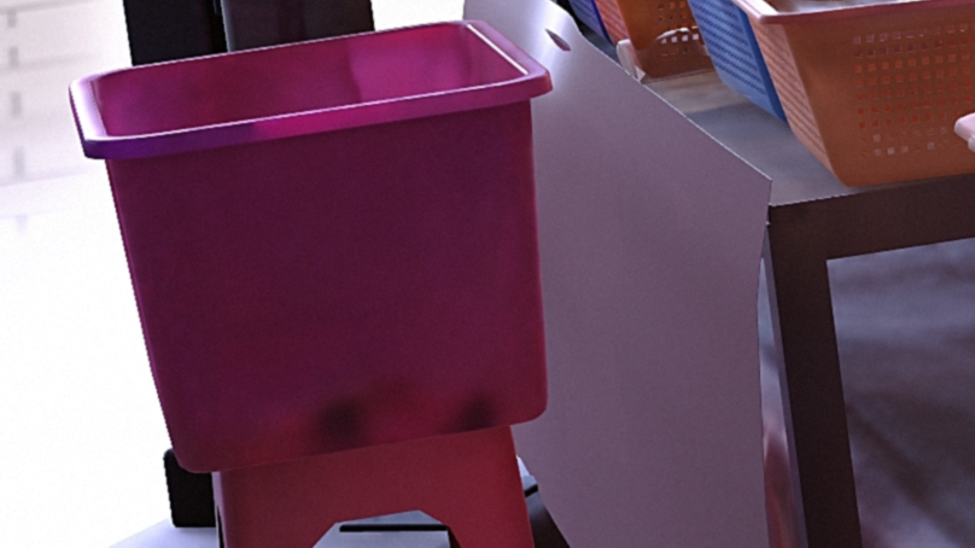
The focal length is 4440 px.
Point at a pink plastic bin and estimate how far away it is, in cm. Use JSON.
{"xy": [286, 279], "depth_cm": 379.3}
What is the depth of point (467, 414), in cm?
383.9
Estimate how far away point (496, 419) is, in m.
3.845
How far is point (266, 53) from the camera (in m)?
4.268
